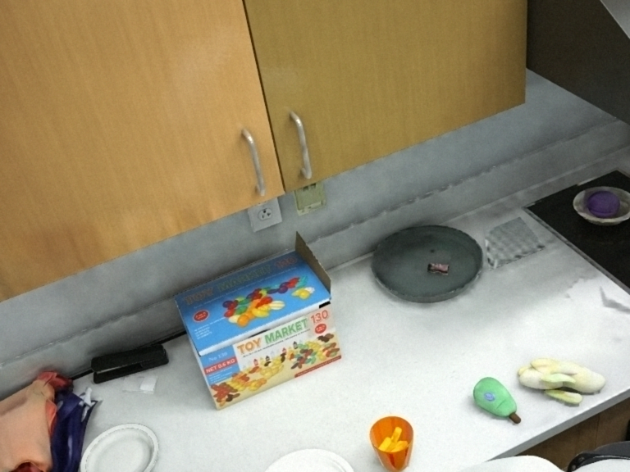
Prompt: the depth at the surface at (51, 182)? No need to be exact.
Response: About 3 feet.

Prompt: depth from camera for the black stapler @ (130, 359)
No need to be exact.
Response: It's 5 feet away.

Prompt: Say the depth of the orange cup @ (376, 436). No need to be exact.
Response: Somewhere near 4 feet.

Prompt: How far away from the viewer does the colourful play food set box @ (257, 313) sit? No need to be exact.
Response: Roughly 5 feet.

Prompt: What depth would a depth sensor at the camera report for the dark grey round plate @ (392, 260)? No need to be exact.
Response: 6 feet, roughly.

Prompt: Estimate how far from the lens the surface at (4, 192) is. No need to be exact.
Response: The surface at (4, 192) sits about 3 feet away.

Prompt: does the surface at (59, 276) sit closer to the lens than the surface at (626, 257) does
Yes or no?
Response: Yes.

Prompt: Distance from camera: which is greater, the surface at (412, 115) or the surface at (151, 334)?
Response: The surface at (151, 334) is further away.

